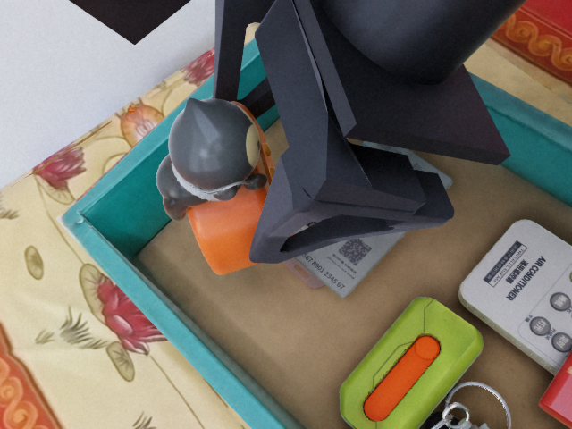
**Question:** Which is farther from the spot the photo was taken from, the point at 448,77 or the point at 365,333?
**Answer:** The point at 365,333.

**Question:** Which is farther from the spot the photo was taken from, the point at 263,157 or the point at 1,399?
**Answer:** The point at 1,399.

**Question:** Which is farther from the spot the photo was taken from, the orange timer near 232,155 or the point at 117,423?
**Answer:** The point at 117,423.

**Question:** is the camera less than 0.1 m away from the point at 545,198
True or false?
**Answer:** False.

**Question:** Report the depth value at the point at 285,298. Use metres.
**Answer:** About 0.319 m.

